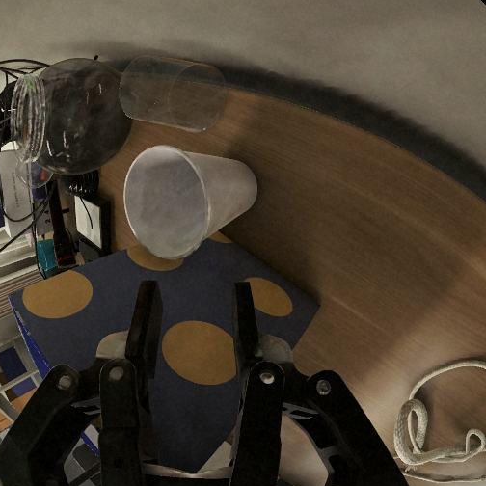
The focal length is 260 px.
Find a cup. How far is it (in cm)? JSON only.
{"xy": [209, 191], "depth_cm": 17.4}
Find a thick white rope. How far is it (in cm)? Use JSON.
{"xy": [398, 429], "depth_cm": 17.3}
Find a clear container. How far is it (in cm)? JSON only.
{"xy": [193, 85], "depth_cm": 20.4}
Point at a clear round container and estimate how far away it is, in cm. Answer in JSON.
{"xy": [89, 114], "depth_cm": 24.5}
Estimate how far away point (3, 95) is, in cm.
56.8
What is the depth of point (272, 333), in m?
0.193
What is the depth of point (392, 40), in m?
0.059
